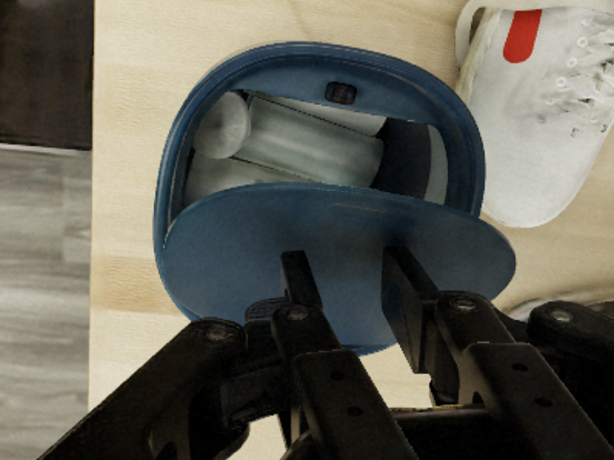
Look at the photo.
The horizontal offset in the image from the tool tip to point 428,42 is 8.9 centimetres right.
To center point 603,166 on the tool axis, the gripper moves 21.5 centimetres right and 1.7 centimetres down.
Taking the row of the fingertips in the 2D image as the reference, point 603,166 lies above it.
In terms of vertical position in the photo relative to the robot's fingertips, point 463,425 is further down.
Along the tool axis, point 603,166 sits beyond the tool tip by 19.5 centimetres.
